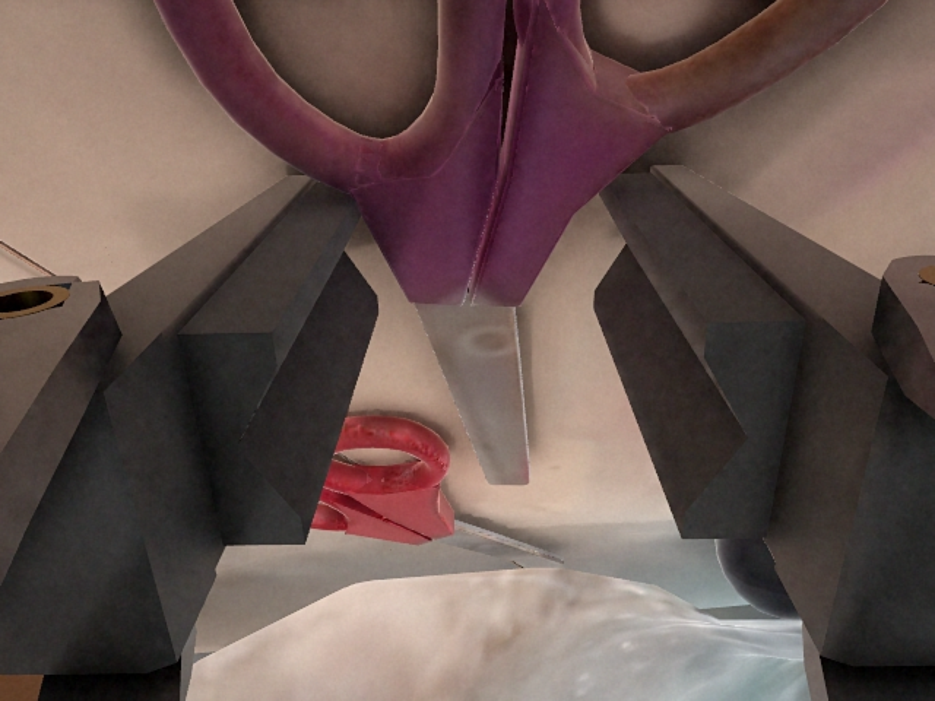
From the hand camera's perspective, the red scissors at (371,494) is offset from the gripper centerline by 89 millimeters down.
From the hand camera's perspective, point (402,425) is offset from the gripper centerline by 58 millimeters down.
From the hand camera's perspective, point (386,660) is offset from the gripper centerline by 157 millimeters down.
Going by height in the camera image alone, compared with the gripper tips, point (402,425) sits lower.
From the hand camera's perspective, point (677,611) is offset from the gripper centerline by 149 millimeters down.
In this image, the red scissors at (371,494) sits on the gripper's left.
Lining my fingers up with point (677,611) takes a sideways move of 66 millimeters right.
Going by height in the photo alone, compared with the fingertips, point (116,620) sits lower.
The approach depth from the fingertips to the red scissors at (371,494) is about 59 millimeters.
